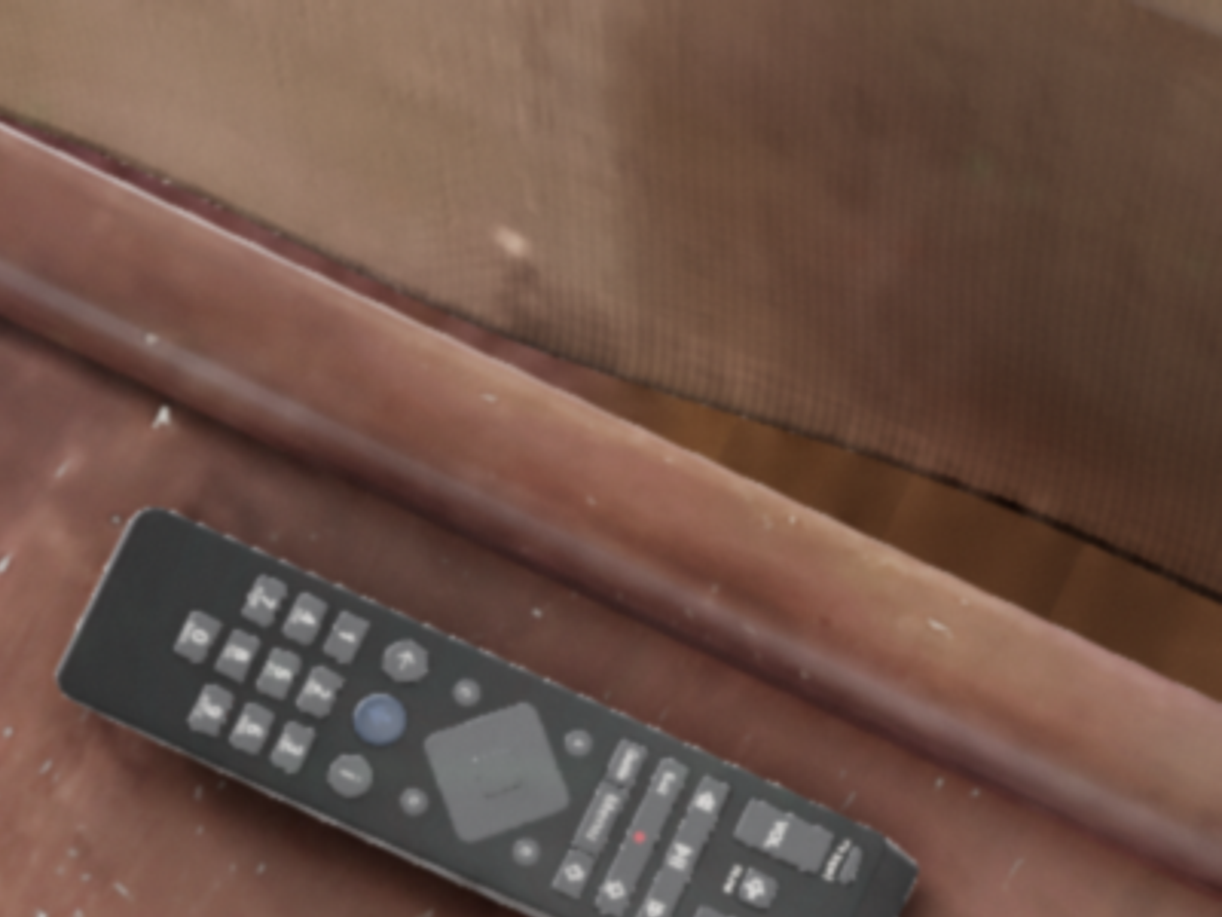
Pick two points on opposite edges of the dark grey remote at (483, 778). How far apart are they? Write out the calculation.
Physical size: about 4.7 cm
Edges: (440, 873), (533, 672)
Size in the image = sqrt((533 - 440)^2 + (873 - 672)^2) = 221 px
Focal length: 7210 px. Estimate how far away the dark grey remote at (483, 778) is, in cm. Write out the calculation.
Distance = focal length * physical size / size in the image = 7210 * 4.7 / 221 = 153.3 cm
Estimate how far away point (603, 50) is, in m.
1.958
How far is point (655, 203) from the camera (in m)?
2.054
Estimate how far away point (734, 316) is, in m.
2.121
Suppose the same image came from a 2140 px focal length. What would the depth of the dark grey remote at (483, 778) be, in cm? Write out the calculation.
Distance = focal length * physical size / size in the image = 2140 * 4.7 / 221 = 45.5 cm
